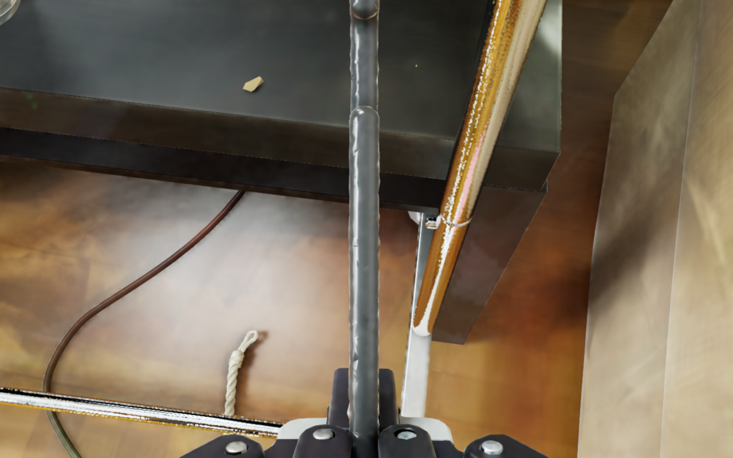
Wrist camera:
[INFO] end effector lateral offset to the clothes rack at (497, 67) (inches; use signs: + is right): 2.3
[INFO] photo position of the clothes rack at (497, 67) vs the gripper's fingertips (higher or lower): higher
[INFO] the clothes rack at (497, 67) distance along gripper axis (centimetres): 12.3
